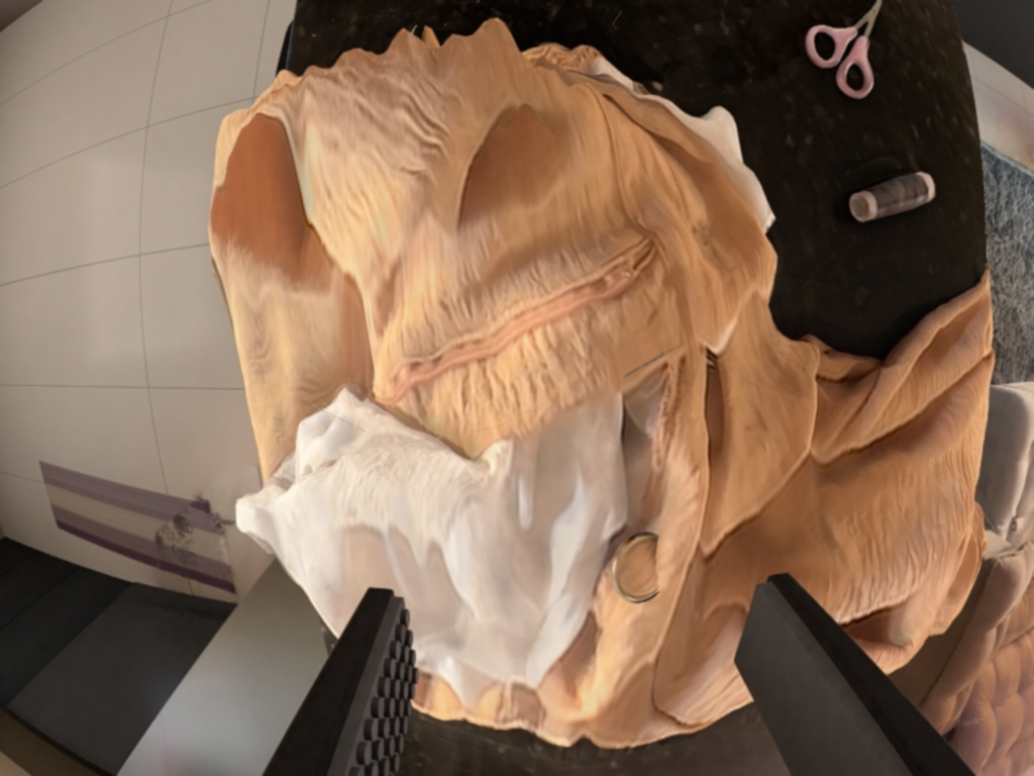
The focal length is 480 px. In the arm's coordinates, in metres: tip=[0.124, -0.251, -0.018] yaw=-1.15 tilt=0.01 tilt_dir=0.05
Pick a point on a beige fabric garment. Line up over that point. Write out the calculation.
Beige fabric garment: pixel (504, 248)
Spot straight below the gripper: (557, 485)
Error right in the image ≈ -0.016 m
Error up in the image ≈ 0.071 m
Image right, in the arm's axes = (cos(yaw), sin(yaw)) = (cos(-1.15), sin(-1.15)) = (0.408, -0.913)
Image up, in the arm's axes = (-sin(yaw), cos(yaw)) = (0.913, 0.408)
Move = error right × image right + error up × image up = -0.016 × (0.408, -0.913) + 0.071 × (0.913, 0.408) = (0.058, 0.044) m
Target = tip + move = (0.124, -0.251) + (0.058, 0.044) = (0.182, -0.207) m
Length of the move = √(0.058² + 0.044²) = 0.073 m
Lined up to begin with (within 0.02 m)? 0.073 ≥ 0.02, so no
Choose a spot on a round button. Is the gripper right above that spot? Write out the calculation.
Round button: pixel (631, 580)
Spot straight below the gripper: (557, 485)
Error right in the image ≈ 0.021 m
Error up in the image ≈ -0.024 m
Image right, in the arm's axes = (cos(yaw), sin(yaw)) = (cos(-1.15), sin(-1.15)) = (0.408, -0.913)
Image up, in the arm's axes = (-sin(yaw), cos(yaw)) = (0.913, 0.408)
Move = error right × image right + error up × image up = 0.021 × (0.408, -0.913) + (-0.024) × (0.913, 0.408) = (-0.013, -0.029) m
Target = tip + move = (0.124, -0.251) + (-0.013, -0.029) = (0.111, -0.280) m
Length of the move = √((-0.013)² + (-0.029)²) = 0.032 m
Lined up (within 0.02 m)? 0.032 ≥ 0.02, so no
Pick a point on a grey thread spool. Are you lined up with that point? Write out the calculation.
Grey thread spool: pixel (890, 202)
Spot straight below the gripper: (557, 485)
Error right in the image ≈ 0.161 m
Error up in the image ≈ 0.109 m
Image right, in the arm's axes = (cos(yaw), sin(yaw)) = (cos(-1.15), sin(-1.15)) = (0.408, -0.913)
Image up, in the arm's axes = (-sin(yaw), cos(yaw)) = (0.913, 0.408)
Move = error right × image right + error up × image up = 0.161 × (0.408, -0.913) + 0.109 × (0.913, 0.408) = (0.165, -0.103) m
Target = tip + move = (0.124, -0.251) + (0.165, -0.103) = (0.289, -0.354) m
Length of the move = √(0.165² + (-0.103)²) = 0.195 m
Lined up (within 0.02 m)? 0.195 ≥ 0.02, so no
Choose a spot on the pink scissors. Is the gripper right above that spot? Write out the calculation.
Pink scissors: pixel (854, 58)
Spot straight below the gripper: (557, 485)
Error right in the image ≈ 0.156 m
Error up in the image ≈ 0.187 m
Image right, in the arm's axes = (cos(yaw), sin(yaw)) = (cos(-1.15), sin(-1.15)) = (0.408, -0.913)
Image up, in the arm's axes = (-sin(yaw), cos(yaw)) = (0.913, 0.408)
Move = error right × image right + error up × image up = 0.156 × (0.408, -0.913) + 0.187 × (0.913, 0.408) = (0.234, -0.066) m
Target = tip + move = (0.124, -0.251) + (0.234, -0.066) = (0.358, -0.317) m
Length of the move = √(0.234² + (-0.066)²) = 0.243 m
Lined up (within 0.02 m)? 0.243 ≥ 0.02, so no
